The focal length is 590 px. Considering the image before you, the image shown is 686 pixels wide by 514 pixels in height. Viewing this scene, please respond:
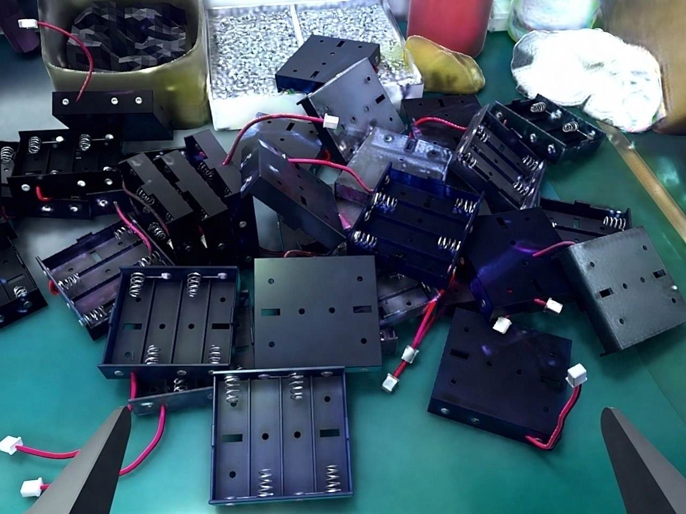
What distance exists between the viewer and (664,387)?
313mm

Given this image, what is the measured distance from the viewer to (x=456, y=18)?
0.474 meters

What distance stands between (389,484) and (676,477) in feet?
0.609

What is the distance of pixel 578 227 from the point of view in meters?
0.387

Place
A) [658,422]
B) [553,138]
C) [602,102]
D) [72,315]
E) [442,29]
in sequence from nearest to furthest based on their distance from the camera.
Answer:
[658,422] → [72,315] → [553,138] → [602,102] → [442,29]

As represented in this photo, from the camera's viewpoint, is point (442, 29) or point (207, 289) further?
point (442, 29)

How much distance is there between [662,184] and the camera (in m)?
0.415

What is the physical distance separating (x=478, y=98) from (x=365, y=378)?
271 millimetres

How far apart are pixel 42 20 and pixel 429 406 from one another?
0.379 meters

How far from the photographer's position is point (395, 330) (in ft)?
1.092

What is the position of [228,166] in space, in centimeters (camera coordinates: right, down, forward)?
(-6.3, -5.0, 32.4)

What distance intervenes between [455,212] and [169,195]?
0.172 m

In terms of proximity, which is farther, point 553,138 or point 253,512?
point 553,138

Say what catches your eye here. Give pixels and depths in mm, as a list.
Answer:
- white crumpled cloth (613,86): 447 mm
- black battery holder (275,474): 274 mm

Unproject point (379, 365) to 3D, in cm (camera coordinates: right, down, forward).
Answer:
(1.8, 5.3, 29.0)

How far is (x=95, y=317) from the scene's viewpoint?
32.1cm

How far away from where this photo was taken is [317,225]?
30.8 cm

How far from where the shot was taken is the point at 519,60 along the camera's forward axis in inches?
19.43
